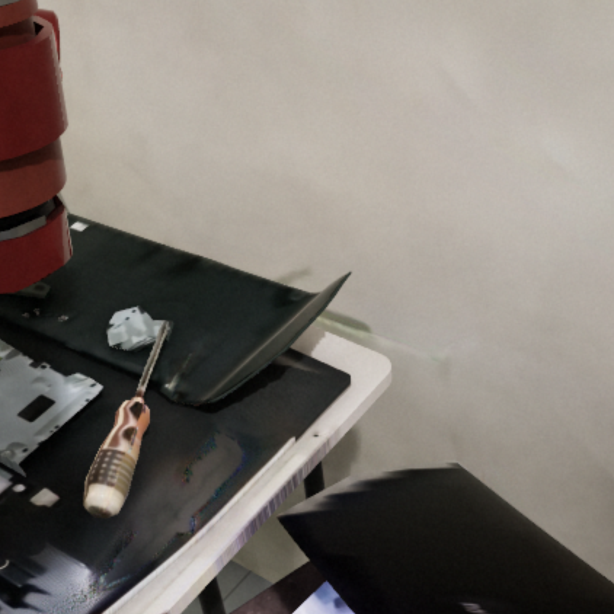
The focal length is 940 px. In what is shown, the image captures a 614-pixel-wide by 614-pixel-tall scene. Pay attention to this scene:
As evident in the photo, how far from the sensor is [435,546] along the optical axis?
73.0 centimetres

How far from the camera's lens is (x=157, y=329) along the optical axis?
0.91 m

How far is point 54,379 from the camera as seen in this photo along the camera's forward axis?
0.87 metres

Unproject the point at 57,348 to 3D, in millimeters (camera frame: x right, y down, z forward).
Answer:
(-241, 43, 920)

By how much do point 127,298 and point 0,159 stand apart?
64.7 cm

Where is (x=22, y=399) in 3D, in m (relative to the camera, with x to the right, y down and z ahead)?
(-0.254, 0.085, 0.848)

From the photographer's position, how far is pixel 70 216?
1.09m

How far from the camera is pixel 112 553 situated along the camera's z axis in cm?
72.9

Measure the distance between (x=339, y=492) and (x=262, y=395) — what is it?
0.13 metres

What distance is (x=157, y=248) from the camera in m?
1.03

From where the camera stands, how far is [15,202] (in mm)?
331

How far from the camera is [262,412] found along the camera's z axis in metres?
0.85

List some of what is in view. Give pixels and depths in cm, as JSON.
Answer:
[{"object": "screwdriver", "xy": [121, 438], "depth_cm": 77.1}, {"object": "black tv back cover", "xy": [230, 345], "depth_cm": 88.7}]

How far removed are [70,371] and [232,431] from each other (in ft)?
0.58

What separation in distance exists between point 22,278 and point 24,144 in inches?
1.96
